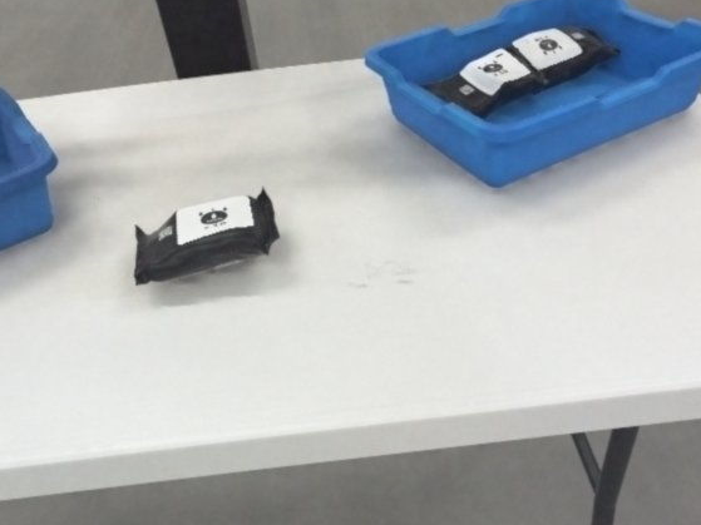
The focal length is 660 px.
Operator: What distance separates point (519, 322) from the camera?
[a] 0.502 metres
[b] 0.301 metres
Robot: [a]
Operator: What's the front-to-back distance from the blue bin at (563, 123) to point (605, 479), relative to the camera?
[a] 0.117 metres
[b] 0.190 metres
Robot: [a]
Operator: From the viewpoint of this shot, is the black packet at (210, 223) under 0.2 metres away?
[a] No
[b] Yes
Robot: [a]
